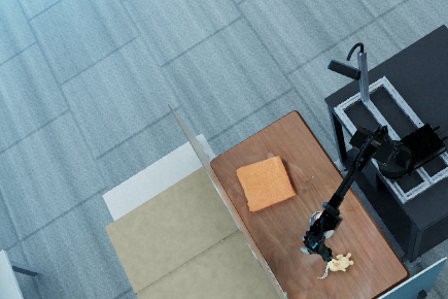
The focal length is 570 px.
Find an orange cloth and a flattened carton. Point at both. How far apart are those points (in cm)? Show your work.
Orange cloth: at (267, 190), depth ≈ 178.1 cm
Flattened carton: at (249, 242), depth ≈ 159.9 cm
Difference in the image plane ≈ 15.0 cm
Depth difference = 178.1 − 159.9 = 18.2 cm
Distance = √(difference in the image plane² + depth difference²) = √(15.0² + 18.2²) = 23.6 cm
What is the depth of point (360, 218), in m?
1.696
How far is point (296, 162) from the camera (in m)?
1.800
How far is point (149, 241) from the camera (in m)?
1.791
